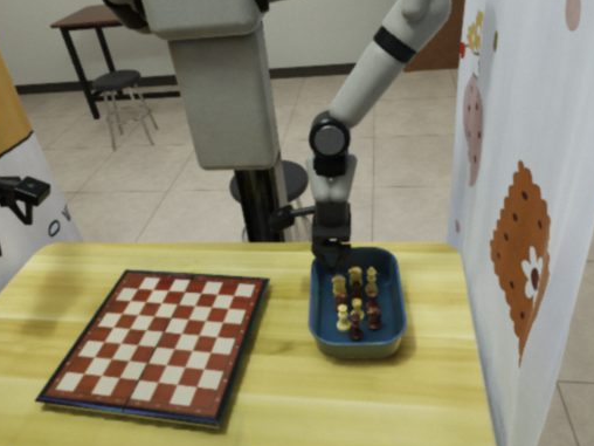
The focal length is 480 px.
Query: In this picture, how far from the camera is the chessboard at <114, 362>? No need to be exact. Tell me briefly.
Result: 84 centimeters or so.
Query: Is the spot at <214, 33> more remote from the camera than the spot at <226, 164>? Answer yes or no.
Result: No
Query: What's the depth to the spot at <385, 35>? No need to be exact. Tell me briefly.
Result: Maybe 66 centimeters.
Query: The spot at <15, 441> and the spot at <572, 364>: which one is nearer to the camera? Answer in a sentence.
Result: The spot at <15, 441> sits closer.
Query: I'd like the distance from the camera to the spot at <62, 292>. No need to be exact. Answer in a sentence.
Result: I'd estimate 104 centimeters.
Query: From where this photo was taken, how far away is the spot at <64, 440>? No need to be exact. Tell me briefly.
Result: 75 centimeters, roughly.
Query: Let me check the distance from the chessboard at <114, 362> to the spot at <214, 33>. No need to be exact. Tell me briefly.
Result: About 60 centimeters.
